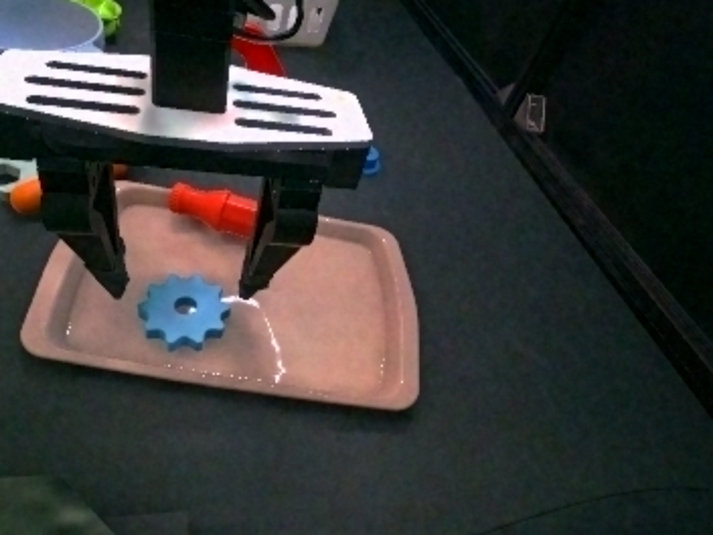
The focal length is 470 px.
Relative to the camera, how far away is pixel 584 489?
0.276 metres

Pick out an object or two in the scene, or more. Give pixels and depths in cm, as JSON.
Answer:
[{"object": "blue gear", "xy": [207, 304], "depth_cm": 26.8}]

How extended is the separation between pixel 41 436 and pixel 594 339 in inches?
13.84

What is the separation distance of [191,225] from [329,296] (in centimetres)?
11.0

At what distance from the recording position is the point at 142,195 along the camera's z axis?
319mm

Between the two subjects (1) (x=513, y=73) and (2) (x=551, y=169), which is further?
(1) (x=513, y=73)

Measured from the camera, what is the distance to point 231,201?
0.309 metres

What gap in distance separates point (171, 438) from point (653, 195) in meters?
0.398

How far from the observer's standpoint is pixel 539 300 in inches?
14.79

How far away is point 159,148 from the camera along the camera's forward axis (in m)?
0.179

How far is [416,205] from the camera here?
0.418 meters

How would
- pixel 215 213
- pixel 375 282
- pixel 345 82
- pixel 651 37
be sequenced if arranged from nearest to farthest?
pixel 215 213 → pixel 375 282 → pixel 651 37 → pixel 345 82

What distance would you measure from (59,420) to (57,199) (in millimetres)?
110

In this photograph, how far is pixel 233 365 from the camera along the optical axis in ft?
0.841

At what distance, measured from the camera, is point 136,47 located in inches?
18.94

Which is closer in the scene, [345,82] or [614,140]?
[614,140]

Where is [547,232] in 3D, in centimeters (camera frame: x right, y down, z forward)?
(15.8, -3.0, 44.3)

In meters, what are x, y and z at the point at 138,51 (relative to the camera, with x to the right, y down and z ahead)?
(-0.235, -0.229, 0.476)
